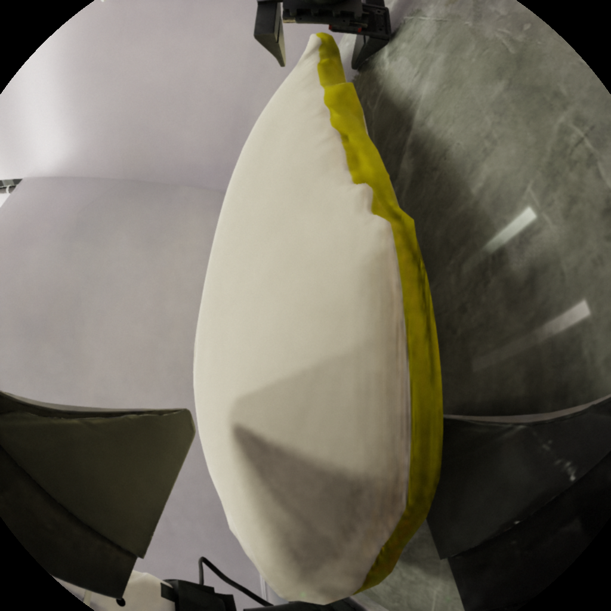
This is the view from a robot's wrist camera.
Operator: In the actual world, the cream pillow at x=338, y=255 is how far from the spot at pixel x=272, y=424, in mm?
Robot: 52
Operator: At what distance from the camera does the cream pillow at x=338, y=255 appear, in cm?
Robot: 7
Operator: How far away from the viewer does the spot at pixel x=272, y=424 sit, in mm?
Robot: 70
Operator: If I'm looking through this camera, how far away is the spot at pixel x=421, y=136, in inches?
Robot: 5
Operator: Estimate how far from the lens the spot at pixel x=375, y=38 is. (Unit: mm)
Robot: 145
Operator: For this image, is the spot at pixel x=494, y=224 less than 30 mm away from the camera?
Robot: Nope
